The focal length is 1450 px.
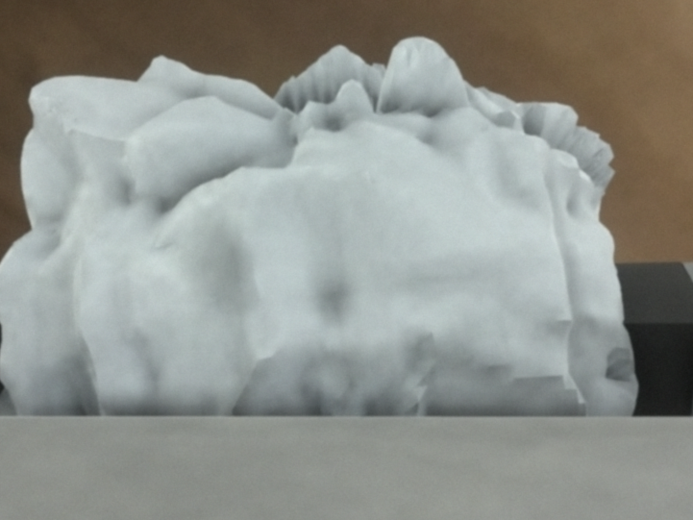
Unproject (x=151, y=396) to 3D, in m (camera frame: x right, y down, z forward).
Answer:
(-0.017, 0.012, 0.126)

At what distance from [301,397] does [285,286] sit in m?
0.01

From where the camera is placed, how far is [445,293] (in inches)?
4.91

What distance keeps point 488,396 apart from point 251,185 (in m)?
0.03

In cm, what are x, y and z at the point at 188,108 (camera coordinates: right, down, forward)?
(-1.5, -1.4, 13.6)

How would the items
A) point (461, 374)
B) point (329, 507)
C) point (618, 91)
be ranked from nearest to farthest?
1. point (329, 507)
2. point (461, 374)
3. point (618, 91)

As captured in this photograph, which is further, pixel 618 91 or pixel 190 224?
pixel 618 91

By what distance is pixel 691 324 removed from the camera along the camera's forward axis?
0.15m

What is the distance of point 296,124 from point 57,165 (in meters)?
0.02

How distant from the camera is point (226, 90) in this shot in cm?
14.5

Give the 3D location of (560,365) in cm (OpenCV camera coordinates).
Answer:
(1.9, 0.9, 12.7)

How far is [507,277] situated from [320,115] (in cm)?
2.4

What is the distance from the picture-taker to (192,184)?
0.13m

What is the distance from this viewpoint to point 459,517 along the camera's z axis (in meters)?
0.10

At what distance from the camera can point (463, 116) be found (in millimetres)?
137

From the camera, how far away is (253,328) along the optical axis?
0.12 metres

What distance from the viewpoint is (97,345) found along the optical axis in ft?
0.41

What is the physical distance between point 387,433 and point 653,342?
0.154 ft

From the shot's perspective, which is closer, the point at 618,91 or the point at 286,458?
the point at 286,458

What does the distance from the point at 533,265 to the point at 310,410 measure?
0.02 m

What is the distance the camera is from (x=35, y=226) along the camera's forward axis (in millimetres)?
142

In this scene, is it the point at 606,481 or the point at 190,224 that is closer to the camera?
the point at 606,481

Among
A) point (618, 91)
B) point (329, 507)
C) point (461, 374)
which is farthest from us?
point (618, 91)
